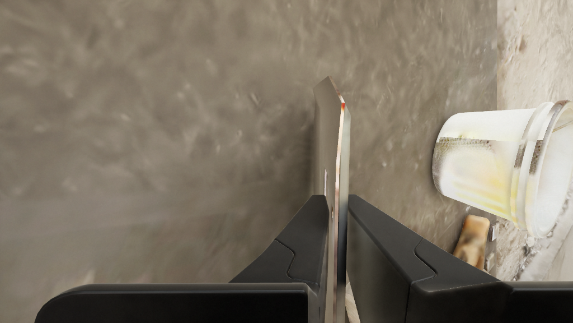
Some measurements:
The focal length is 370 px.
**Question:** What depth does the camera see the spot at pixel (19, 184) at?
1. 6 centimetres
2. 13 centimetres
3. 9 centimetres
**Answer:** 2

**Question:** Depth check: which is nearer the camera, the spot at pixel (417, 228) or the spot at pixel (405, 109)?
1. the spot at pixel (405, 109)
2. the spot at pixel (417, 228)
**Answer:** 1

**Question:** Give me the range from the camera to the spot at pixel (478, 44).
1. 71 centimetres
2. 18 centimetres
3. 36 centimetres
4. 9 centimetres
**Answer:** 3

